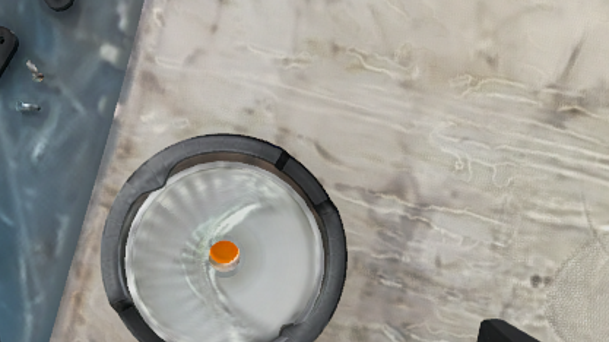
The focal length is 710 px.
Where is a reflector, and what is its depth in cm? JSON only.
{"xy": [266, 291], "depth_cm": 19.2}
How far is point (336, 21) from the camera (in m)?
0.229
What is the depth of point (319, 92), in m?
0.229
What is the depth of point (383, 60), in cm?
22.8
